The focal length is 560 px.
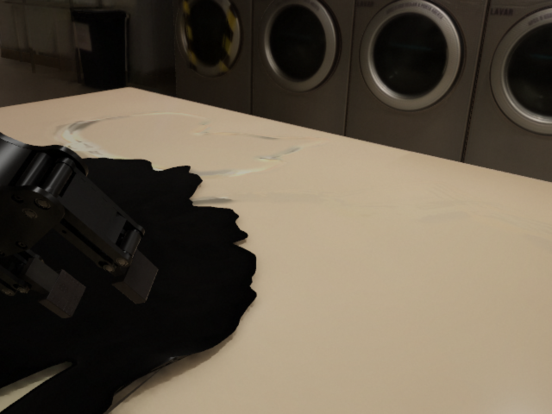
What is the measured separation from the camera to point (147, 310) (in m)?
0.441

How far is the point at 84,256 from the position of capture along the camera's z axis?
51.9 centimetres

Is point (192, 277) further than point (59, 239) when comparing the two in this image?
No

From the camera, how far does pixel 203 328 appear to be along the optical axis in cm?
42.0

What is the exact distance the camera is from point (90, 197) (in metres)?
0.224

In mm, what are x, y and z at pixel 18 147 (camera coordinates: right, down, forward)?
(-102, -23, 219)

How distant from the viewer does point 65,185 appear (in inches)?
8.59

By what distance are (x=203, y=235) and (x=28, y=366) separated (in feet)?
0.755

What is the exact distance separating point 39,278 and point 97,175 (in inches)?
18.78

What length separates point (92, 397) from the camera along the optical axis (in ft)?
1.122

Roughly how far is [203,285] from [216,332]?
7.1cm

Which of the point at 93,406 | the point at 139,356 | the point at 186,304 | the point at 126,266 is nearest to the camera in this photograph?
the point at 126,266

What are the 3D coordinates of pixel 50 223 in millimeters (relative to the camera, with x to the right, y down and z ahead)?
(-88, 7, 216)

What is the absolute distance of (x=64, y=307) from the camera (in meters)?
0.278

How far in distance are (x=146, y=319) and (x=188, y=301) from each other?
0.039 metres

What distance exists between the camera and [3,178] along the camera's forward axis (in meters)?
0.209

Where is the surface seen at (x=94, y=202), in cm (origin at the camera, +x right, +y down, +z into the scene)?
(-7.4, -0.2, 22.5)

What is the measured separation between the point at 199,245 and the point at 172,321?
0.130 meters

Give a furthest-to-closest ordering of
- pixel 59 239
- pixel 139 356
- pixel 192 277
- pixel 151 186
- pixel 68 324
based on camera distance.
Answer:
pixel 151 186 > pixel 59 239 > pixel 192 277 > pixel 68 324 > pixel 139 356

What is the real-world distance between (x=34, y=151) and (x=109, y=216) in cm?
3.9

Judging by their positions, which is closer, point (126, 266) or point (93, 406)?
point (126, 266)

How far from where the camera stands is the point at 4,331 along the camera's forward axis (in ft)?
1.342

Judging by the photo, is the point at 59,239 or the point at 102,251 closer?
the point at 102,251
